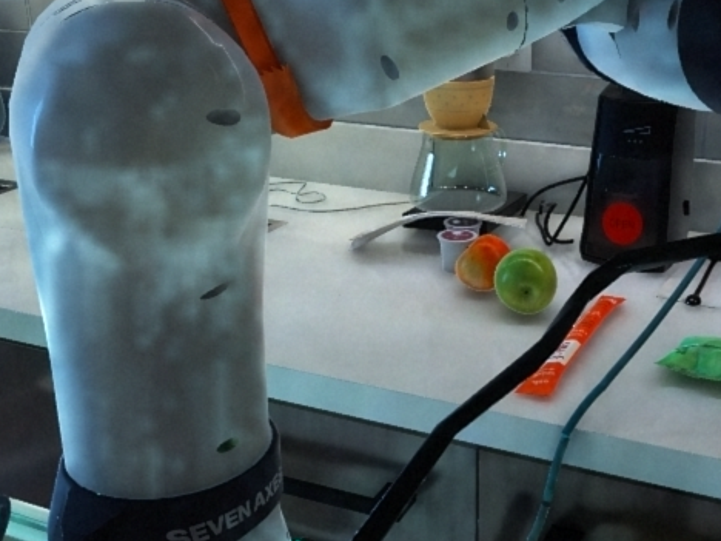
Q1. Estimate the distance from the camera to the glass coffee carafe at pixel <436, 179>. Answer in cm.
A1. 134.2 centimetres

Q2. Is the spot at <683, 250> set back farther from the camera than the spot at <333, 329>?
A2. no

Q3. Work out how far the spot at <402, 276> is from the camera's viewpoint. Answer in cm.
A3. 122.2 centimetres

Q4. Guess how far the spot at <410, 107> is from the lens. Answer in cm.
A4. 151.8 centimetres

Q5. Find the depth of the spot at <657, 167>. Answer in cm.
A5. 114.8 centimetres

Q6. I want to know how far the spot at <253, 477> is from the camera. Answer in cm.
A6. 54.2 centimetres

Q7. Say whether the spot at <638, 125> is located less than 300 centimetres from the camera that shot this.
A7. yes

